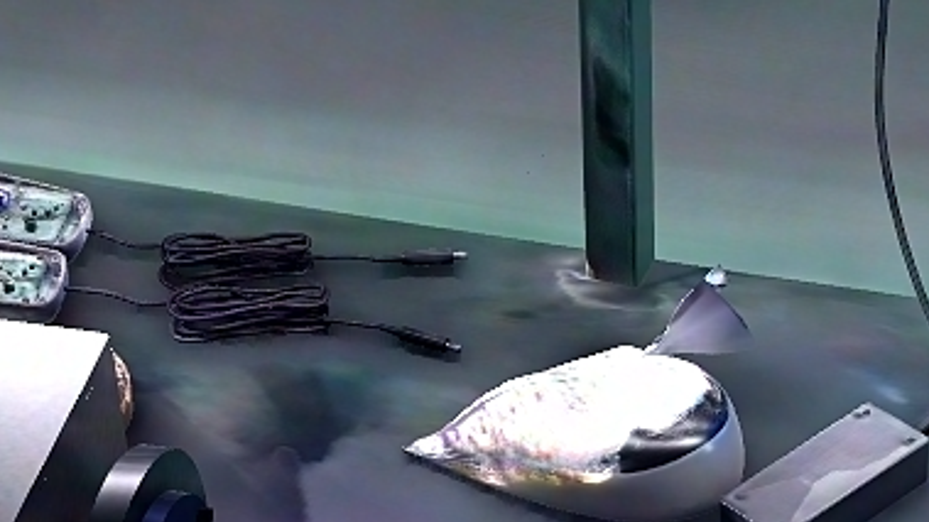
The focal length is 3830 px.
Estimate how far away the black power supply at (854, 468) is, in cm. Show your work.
Physical size ~ 6.8 cm
Edges: (828, 429), (882, 510)
Apparent size = sqrt((882 - 828)**2 + (510 - 429)**2) = 97 px
Depth = focal length * physical size / apparent size = 3830 * 6.8 / 97 = 268.5 cm
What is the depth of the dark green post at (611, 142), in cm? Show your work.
Physical size ~ 5.0 cm
Edges: (583, 143), (651, 142)
Apparent size = sqrt((651 - 583)**2 + (143 - 142)**2) = 68 px
Depth = focal length * physical size / apparent size = 3830 * 5.0 / 68 = 281.6 cm
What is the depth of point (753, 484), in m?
2.597
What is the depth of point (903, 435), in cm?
263.4
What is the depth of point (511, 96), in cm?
301.2
